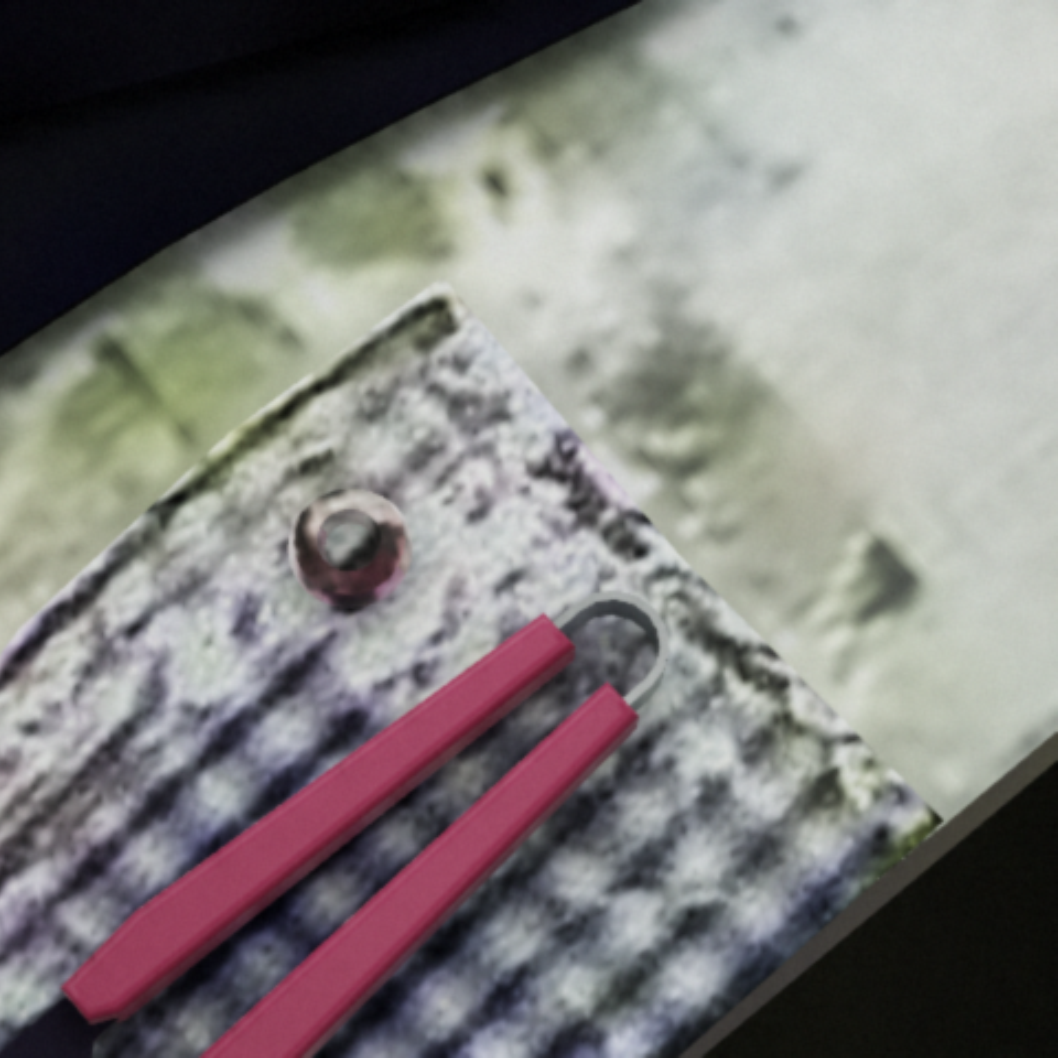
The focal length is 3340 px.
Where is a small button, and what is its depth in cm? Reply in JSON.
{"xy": [331, 530], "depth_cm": 36.3}
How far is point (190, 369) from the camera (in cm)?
37.5
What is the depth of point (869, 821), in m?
0.353
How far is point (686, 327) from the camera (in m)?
0.374
